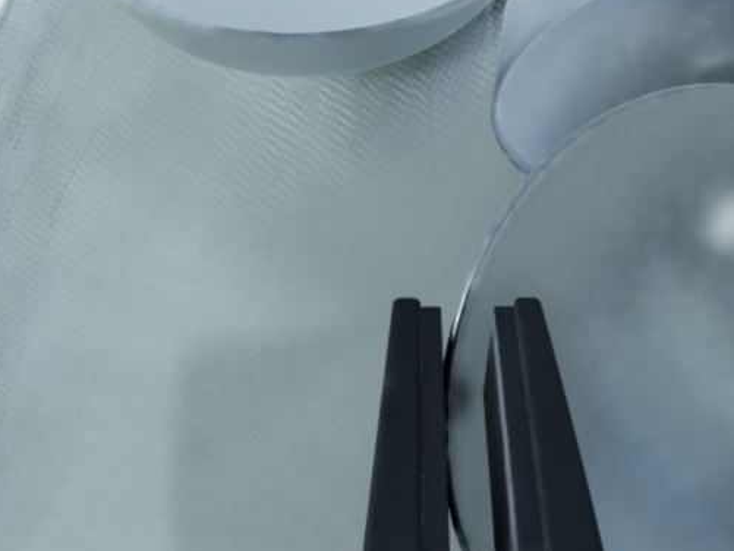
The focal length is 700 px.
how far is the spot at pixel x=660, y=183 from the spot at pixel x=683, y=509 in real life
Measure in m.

roughly 0.071 meters

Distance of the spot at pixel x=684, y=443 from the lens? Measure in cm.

About 14.3 centimeters from the camera.

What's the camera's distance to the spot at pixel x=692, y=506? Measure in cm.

Its depth is about 13.7 centimeters.

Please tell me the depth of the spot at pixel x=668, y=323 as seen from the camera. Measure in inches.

I'd say 5.7 inches.

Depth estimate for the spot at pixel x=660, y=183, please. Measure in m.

That's 0.130 meters.

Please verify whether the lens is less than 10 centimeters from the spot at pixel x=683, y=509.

No.

